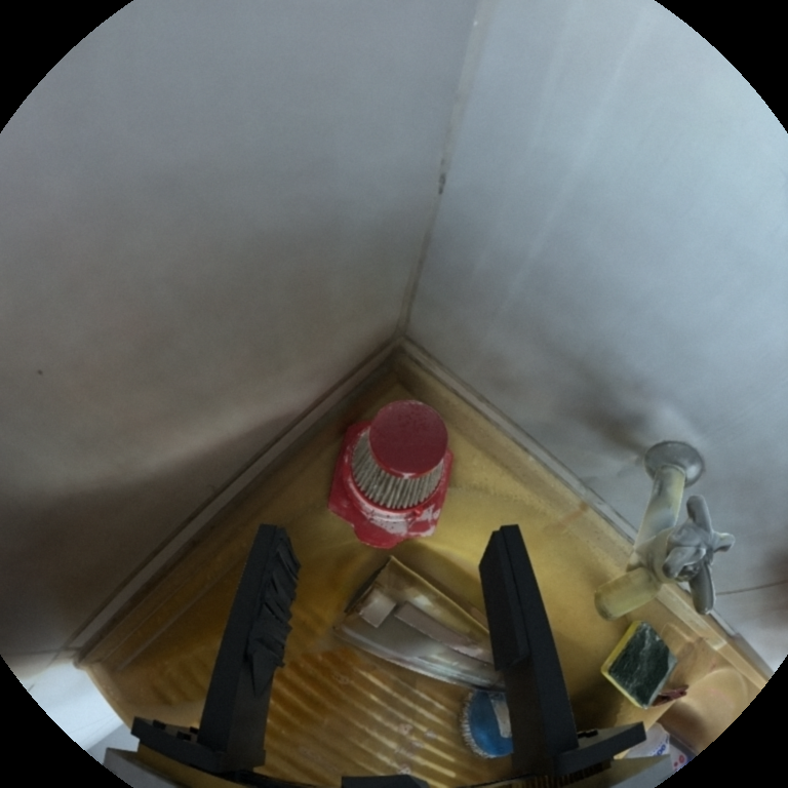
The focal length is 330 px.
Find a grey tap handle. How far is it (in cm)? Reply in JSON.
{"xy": [694, 562], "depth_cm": 8.9}
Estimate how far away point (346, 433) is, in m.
0.283
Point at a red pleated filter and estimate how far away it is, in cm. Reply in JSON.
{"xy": [412, 465], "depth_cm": 17.9}
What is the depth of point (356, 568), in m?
0.348
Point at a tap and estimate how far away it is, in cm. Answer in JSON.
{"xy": [665, 496], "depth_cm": 14.5}
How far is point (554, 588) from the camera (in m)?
0.299
